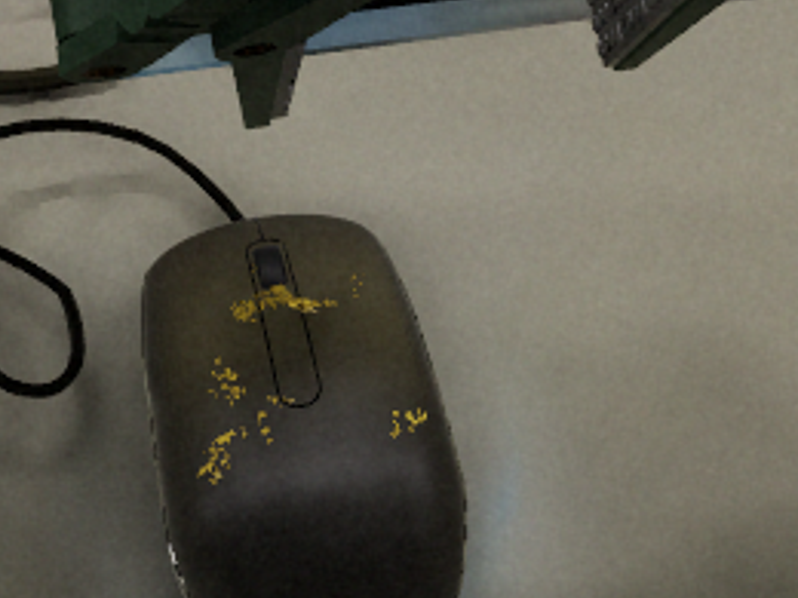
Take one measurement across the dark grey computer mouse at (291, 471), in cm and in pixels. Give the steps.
Real span: about 5.9 cm
Edges: (160, 498), (453, 440)
Apparent span = sqrt((453 - 160)^2 + (498 - 440)^2) = 299 px
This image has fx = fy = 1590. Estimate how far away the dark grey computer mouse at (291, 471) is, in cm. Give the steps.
Distance from the camera = focal length * real span / apparent span = 1590 * 5.9 / 299 = 31.4 cm
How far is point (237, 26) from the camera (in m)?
0.21
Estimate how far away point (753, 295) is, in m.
0.39
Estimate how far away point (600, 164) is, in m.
0.41
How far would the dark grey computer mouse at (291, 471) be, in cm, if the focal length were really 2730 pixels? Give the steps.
Distance from the camera = focal length * real span / apparent span = 2730 * 5.9 / 299 = 53.9 cm
